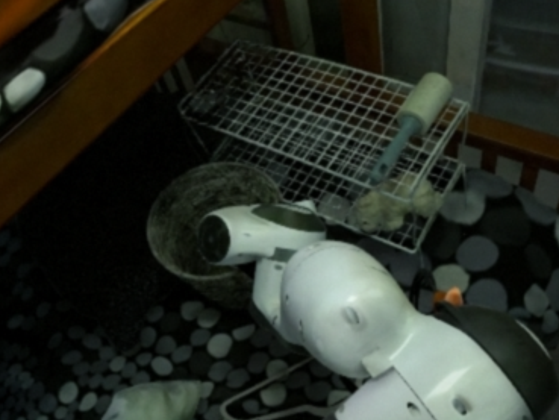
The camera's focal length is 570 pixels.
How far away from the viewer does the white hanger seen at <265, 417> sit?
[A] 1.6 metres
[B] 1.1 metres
B

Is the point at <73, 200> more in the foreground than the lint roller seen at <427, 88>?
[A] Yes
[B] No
B

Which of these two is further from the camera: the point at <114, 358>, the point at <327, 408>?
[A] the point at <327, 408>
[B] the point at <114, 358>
B

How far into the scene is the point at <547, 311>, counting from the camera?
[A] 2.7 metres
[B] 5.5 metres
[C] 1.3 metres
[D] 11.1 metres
C

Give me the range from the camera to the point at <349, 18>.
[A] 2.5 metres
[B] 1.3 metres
B

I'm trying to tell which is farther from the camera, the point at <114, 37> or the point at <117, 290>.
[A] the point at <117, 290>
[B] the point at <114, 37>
A

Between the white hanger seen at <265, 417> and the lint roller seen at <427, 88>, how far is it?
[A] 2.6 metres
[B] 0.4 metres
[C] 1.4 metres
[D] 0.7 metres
D

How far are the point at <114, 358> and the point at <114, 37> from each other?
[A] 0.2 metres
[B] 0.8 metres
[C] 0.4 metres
B

